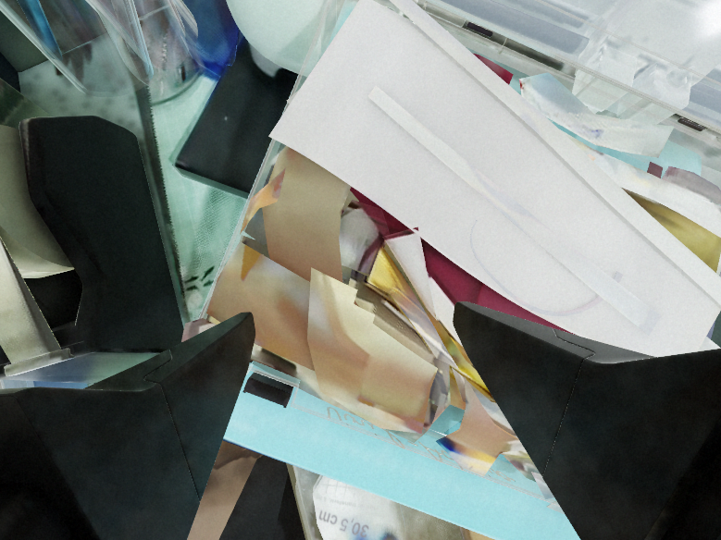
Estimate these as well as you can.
range to the point at (x=486, y=149) - 7 in.
the black tape dispenser @ (x=28, y=240) depth value - 6 in.
deeper of the large white paper sheet @ (x=346, y=124) and the point at (x=650, y=152) - The point at (x=650, y=152).
the long white paper strip @ (x=663, y=239) / the point at (x=486, y=149) distance - 5 in.
the long white paper strip @ (x=663, y=239) depth value - 7 in.
the large white paper sheet @ (x=346, y=124) ↔ the black tape dispenser @ (x=28, y=240) distance - 7 in.
the point at (x=520, y=125) depth estimate - 7 in.
